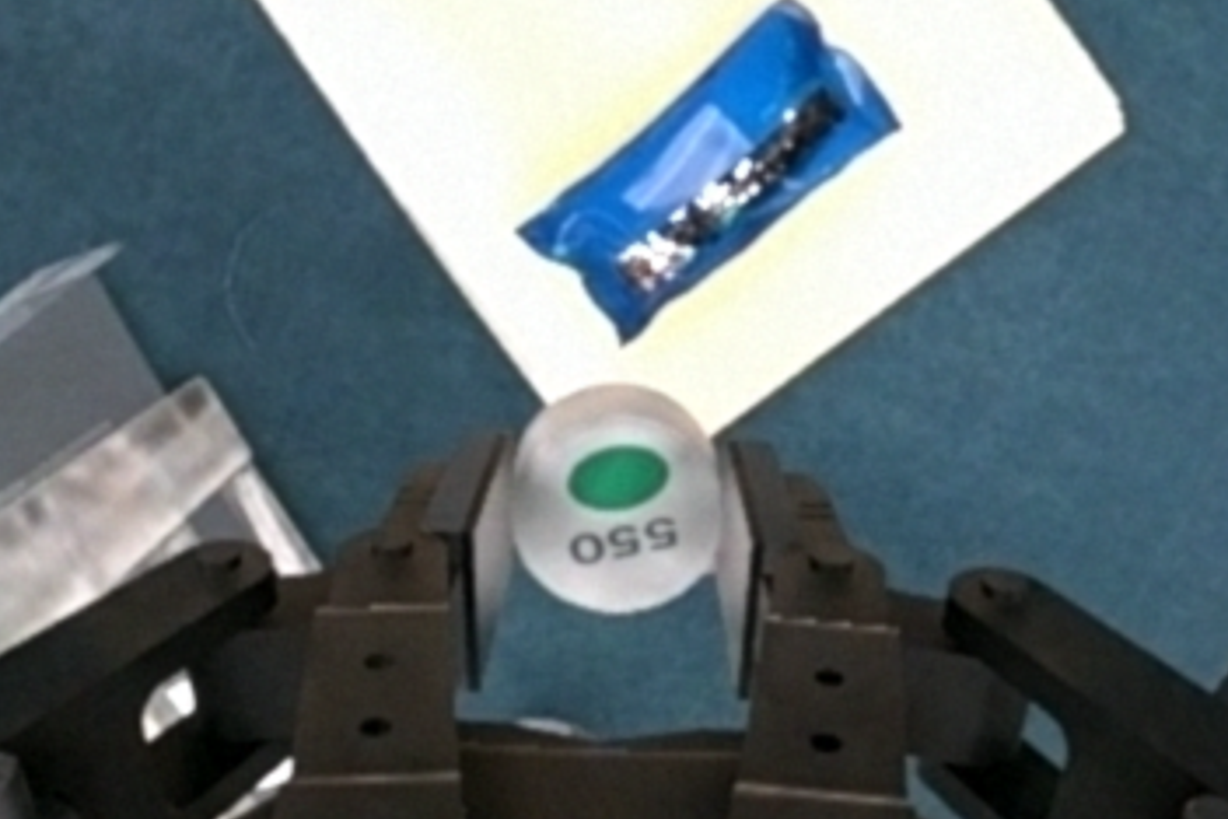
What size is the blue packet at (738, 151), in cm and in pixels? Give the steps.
Actual span ≈ 12.0 cm
Opposite edges: (584, 286), (849, 54)
Apparent span = √((849 - 584)² + (286 - 54)²) = 352 px
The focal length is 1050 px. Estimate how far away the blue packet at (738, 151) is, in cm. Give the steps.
Distance = focal length × actual span / apparent span = 1050 × 12.0 / 352 = 35.8 cm
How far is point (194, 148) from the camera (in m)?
0.356
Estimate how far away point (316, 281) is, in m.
0.372
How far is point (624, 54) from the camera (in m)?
0.342
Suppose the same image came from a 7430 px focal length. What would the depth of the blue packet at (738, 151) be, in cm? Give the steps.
Distance = focal length × actual span / apparent span = 7430 × 12.0 / 352 = 253.3 cm
